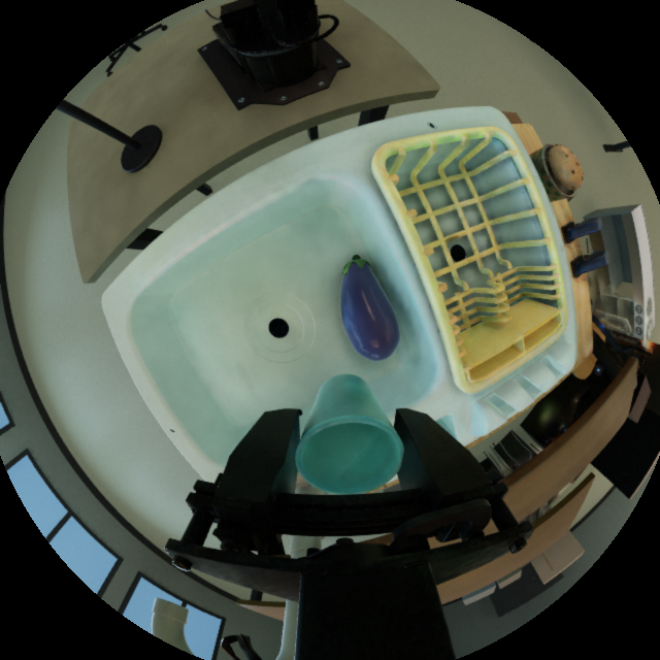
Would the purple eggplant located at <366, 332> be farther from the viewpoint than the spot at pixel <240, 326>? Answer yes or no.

no

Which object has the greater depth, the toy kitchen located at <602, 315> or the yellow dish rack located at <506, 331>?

toy kitchen

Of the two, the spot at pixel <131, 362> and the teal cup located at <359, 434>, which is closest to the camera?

teal cup located at <359, 434>

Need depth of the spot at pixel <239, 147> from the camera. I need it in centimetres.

20.9

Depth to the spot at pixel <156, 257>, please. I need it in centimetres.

13.8

